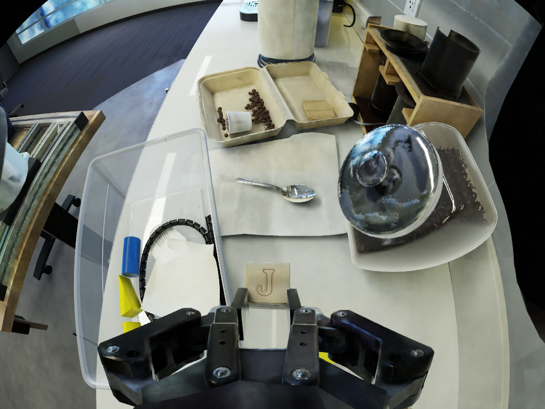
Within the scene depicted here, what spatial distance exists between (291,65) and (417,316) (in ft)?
1.982

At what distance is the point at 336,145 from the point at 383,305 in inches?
12.10

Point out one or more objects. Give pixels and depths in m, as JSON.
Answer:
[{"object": "black cylindrical holder", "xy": [451, 57], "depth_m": 0.223}, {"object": "container", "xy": [286, 80], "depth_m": 0.570}]

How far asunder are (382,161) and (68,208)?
178.7 centimetres

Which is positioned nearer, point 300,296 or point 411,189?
point 411,189

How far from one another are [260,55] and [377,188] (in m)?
0.549

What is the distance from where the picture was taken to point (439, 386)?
10.13 inches

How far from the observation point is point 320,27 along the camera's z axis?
2.030 feet

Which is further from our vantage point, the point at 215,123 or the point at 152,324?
the point at 215,123

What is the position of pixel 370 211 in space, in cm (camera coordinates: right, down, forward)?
(10.2, 0.7, 24.8)

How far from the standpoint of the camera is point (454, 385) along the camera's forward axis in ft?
0.829

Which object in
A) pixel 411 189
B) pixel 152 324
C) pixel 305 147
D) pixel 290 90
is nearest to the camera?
pixel 152 324

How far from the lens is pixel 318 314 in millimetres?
129

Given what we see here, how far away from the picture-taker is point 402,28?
330mm

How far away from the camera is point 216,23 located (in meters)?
0.812

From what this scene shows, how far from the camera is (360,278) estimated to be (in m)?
0.352

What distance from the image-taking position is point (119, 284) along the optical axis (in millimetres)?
313

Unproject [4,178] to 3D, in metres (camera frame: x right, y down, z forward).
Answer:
(-0.567, -0.056, 0.311)
